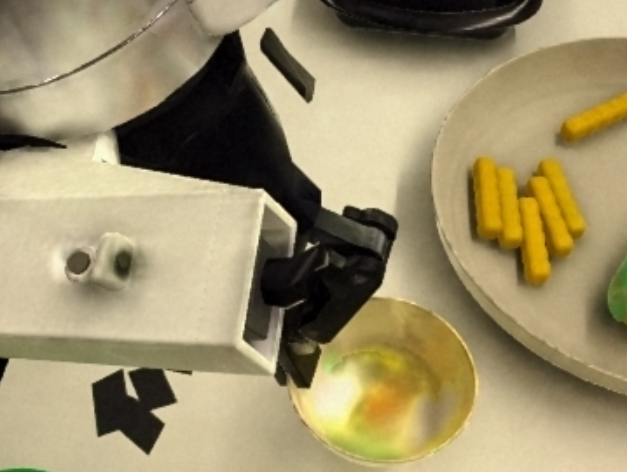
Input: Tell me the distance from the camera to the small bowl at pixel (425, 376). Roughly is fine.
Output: 39 centimeters
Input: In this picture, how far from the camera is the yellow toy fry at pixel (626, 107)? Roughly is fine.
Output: 53 centimeters
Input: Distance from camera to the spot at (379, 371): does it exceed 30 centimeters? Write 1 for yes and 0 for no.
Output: 1
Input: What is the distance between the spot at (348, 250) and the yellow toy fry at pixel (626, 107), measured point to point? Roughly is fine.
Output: 32 centimeters
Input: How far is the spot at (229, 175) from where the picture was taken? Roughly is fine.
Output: 25 centimeters
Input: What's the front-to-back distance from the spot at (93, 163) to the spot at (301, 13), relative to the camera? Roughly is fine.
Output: 41 centimeters
